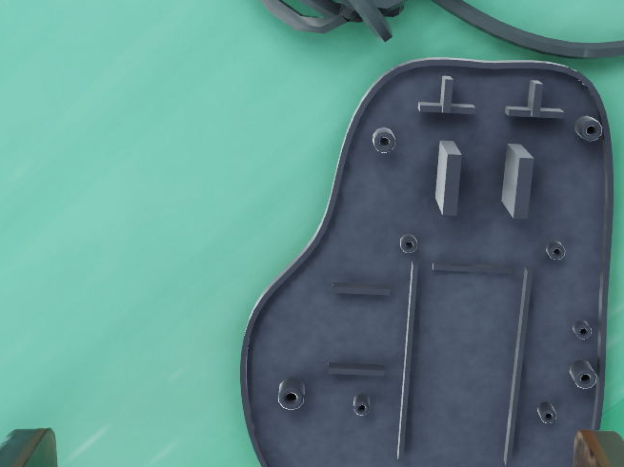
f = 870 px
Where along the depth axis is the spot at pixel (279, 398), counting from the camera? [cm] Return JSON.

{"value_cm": 17.2}

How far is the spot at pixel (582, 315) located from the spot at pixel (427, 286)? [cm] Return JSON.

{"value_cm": 3.1}

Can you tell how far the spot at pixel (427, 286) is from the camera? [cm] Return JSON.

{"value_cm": 16.9}

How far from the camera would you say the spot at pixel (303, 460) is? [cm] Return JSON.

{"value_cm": 18.1}

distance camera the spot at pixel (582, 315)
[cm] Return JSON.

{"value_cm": 17.0}

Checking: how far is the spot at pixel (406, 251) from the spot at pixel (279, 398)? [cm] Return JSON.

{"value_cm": 3.8}

